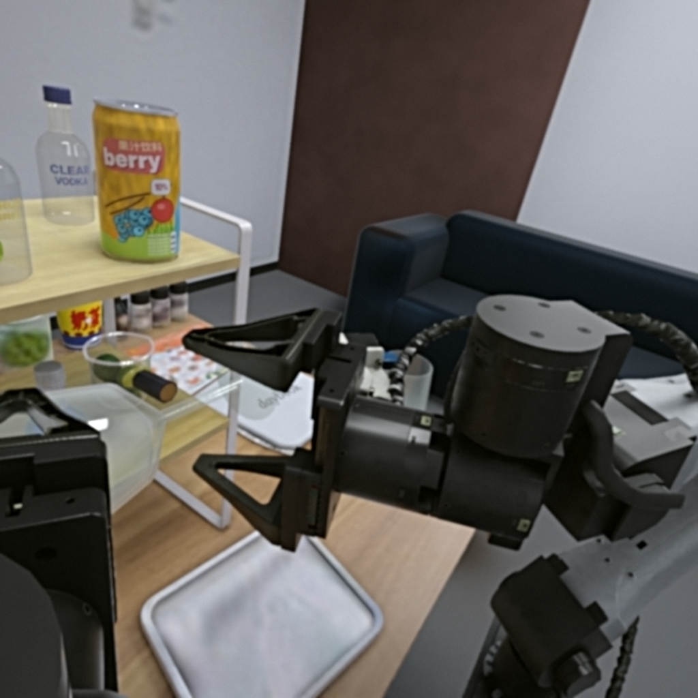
Taking depth into account, what's the distance between the small clear bottle located at (54, 150) and the printed can located at (133, 144), in cm?

approx. 10.5 centimeters

Please tell me the depth of the small clear bottle located at (54, 150) as seen from the camera. (in cm)

approx. 36.8 centimeters

which is nearer, the surface at (358, 567) or the surface at (105, 174)

the surface at (105, 174)

Report the depth value at the surface at (204, 272). (in cm)

approx. 37.9 centimeters

